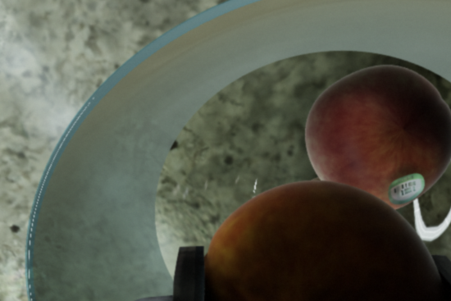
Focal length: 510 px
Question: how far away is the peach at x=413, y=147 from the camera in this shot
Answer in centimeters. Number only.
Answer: 22

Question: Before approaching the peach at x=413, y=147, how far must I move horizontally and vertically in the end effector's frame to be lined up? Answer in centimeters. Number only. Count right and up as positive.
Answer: 6, 3

